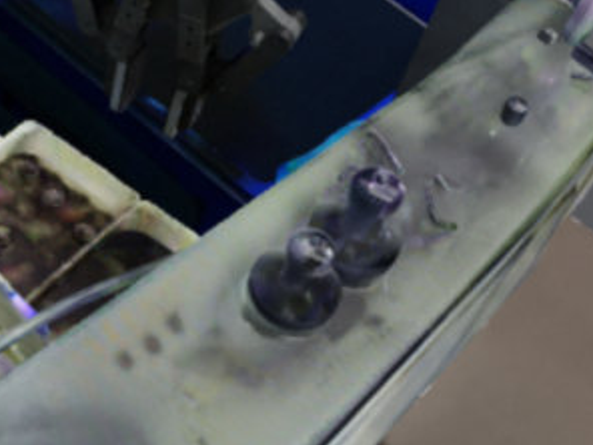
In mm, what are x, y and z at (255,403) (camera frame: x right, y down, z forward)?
(-14, 62, 436)

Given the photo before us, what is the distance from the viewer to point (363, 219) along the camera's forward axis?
462mm

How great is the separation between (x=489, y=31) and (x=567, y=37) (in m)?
0.032

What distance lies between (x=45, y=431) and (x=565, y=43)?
28.2 cm

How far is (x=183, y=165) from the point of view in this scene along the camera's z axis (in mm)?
1423

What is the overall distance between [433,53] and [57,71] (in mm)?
500

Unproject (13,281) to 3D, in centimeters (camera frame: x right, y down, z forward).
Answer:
(-15.1, 3.2, 66.6)

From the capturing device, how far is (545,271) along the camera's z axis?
107.6 centimetres

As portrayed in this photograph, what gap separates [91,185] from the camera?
720 mm

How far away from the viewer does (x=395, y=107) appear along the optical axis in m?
0.524

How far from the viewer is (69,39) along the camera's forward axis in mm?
1428

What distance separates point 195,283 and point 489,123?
0.157m

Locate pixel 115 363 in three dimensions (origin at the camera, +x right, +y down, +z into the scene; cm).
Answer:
(-6.0, 4.7, 41.9)

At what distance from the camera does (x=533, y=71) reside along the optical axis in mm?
542

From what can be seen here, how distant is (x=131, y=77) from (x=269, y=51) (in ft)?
0.310

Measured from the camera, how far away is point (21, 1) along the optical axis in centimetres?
144.7

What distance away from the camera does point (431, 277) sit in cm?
48.7
